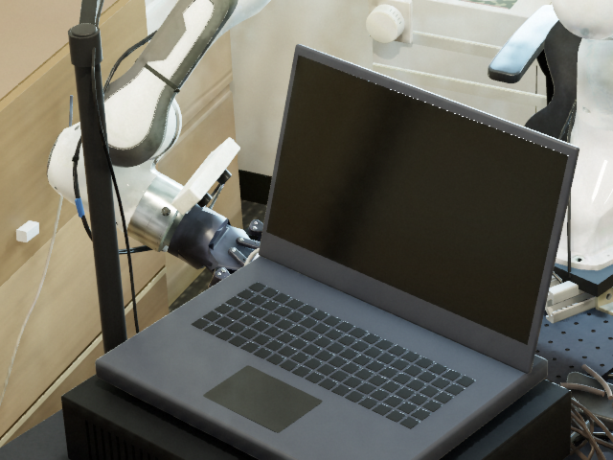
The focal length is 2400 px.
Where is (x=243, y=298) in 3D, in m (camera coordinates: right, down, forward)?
(-0.072, 0.078, 2.744)

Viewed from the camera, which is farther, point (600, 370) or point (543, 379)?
point (600, 370)

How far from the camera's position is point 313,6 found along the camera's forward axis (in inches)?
165.79

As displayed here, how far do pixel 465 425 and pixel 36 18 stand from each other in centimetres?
121.4

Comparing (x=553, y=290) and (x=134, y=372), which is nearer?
(x=134, y=372)

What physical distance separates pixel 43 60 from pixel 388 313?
869 millimetres

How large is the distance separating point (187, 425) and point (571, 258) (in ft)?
1.86

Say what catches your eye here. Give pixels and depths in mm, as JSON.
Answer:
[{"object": "laptop", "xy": [426, 290], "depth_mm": 2664}]

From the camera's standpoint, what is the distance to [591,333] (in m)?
2.87

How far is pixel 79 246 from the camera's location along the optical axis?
3.53 metres

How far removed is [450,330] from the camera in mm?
2650

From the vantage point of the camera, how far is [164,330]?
8.844 feet

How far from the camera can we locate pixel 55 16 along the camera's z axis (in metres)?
3.48

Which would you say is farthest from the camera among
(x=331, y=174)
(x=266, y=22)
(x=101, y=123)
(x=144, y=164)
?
(x=266, y=22)

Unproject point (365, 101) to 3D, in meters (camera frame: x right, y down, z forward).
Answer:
(0.066, -0.144, 2.687)

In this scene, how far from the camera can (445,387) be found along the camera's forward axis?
257.9 centimetres

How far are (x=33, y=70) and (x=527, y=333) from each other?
1032mm

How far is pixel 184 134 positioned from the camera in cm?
412.9
